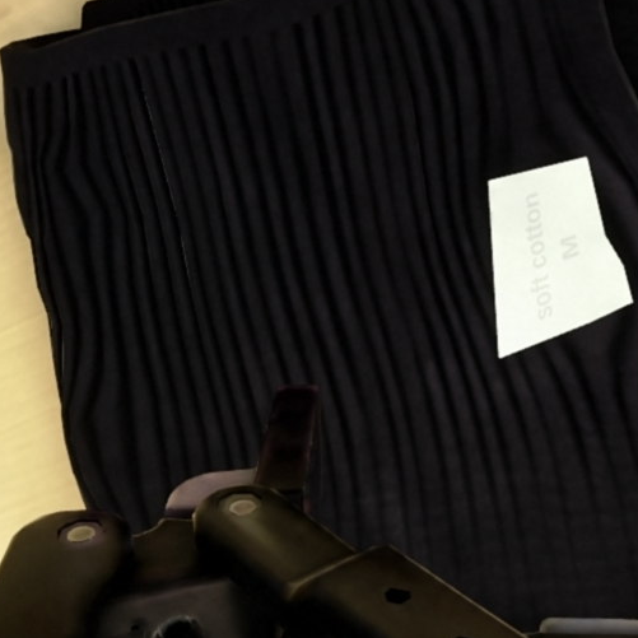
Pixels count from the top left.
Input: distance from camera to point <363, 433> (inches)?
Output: approximately 8.9 inches
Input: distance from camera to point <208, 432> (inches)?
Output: approximately 8.9 inches
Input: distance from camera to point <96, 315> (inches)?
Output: approximately 9.1 inches
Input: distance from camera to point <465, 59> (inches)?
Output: approximately 7.9 inches
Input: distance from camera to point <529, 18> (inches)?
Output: approximately 7.8 inches
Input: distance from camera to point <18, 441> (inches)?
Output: approximately 10.8 inches
